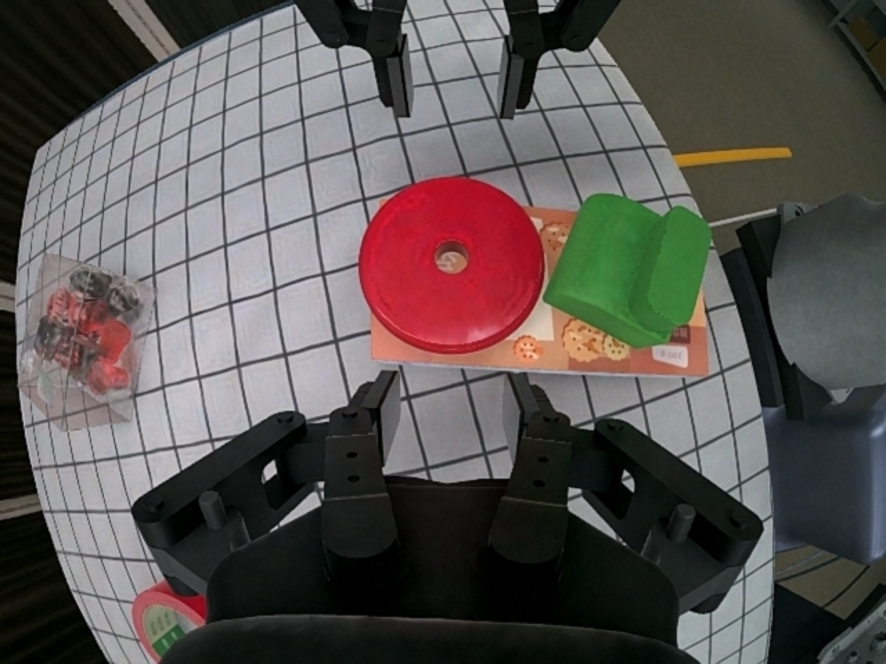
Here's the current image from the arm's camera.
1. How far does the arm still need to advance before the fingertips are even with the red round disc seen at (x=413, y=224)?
0.067 m
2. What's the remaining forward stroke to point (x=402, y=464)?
0.073 m
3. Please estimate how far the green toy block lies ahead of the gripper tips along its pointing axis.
0.038 m
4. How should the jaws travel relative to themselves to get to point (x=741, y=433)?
0.228 m to the right; 0.074 m down; 0.080 m forward
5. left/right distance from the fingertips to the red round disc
0.021 m to the left
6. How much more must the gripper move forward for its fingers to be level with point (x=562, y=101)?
0.181 m
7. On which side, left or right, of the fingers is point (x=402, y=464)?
left
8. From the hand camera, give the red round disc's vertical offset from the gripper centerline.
0.067 m up
